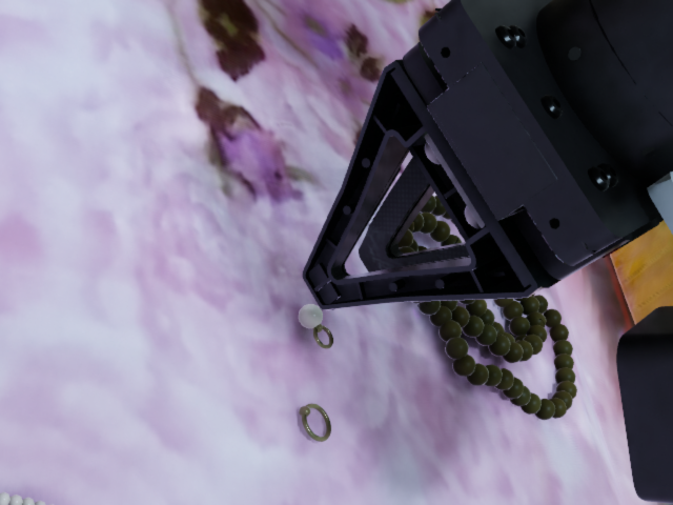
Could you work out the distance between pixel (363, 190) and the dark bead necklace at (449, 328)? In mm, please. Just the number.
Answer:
117
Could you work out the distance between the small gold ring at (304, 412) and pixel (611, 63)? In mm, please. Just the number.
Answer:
140
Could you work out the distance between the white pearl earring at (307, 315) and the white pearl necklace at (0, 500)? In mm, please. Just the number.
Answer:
124
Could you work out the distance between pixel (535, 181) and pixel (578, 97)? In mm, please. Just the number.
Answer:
28
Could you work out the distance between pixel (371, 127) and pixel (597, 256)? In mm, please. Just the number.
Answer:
68
